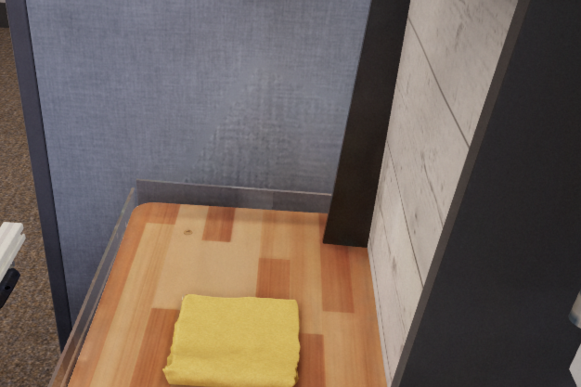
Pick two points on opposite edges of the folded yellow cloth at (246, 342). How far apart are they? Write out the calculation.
Actual size ≈ 10.2 cm
Edges: (172, 338), (299, 346)
Size in pixels = √((299 − 172)² + (346 − 338)²) = 127 px
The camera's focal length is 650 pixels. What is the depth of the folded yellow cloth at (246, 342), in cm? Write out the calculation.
Distance from the camera = focal length × actual size ÷ size in pixels = 650 × 10.2 ÷ 127 = 52.2 cm
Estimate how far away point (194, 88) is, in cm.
66.5
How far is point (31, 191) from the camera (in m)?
1.71
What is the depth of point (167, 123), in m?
0.69
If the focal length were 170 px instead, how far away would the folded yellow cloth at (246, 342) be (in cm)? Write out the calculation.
Distance from the camera = focal length × actual size ÷ size in pixels = 170 × 10.2 ÷ 127 = 13.7 cm
